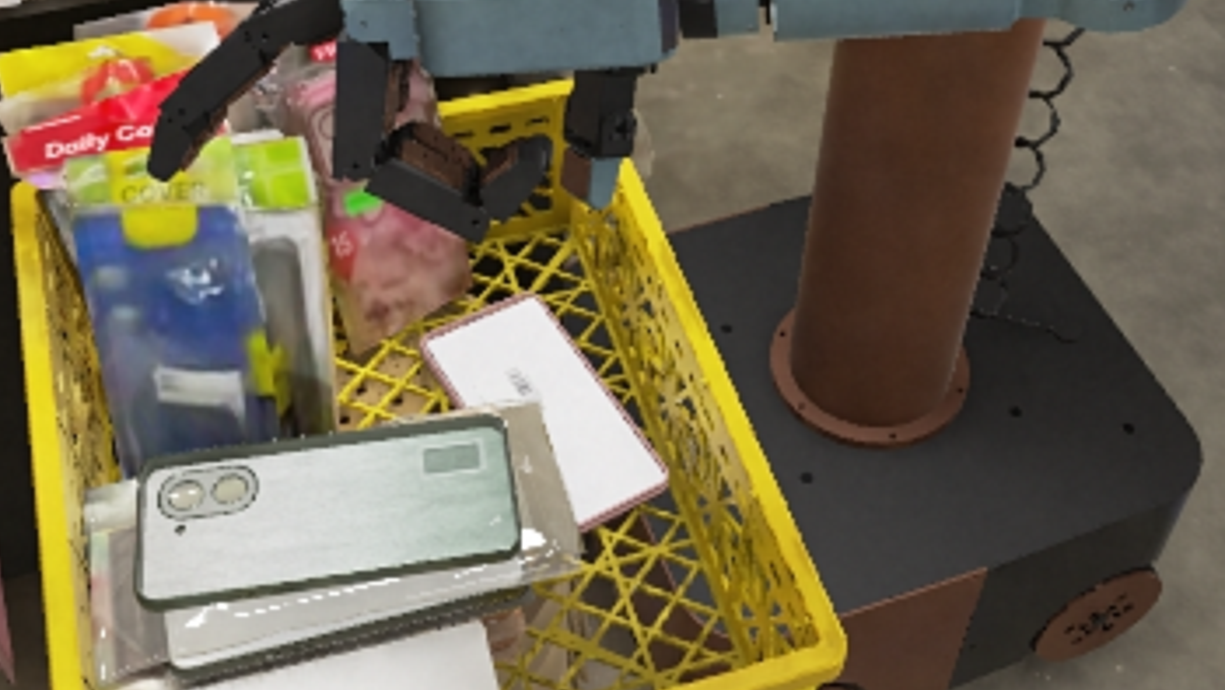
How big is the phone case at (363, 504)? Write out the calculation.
Physical span ≈ 17.3 cm
Endpoints: (137, 537), (514, 483)
Span in the image = √((514 - 137)² + (537 - 483)²) = 381 px
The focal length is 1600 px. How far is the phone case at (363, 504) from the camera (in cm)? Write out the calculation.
Distance from the camera = focal length × physical span / span in the image = 1600 × 17.3 / 381 = 72.7 cm
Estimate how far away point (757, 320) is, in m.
1.57
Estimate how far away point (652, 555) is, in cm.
88.1
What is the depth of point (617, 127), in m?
0.68
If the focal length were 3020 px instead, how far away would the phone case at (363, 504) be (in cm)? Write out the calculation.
Distance from the camera = focal length × physical span / span in the image = 3020 × 17.3 / 381 = 137.1 cm
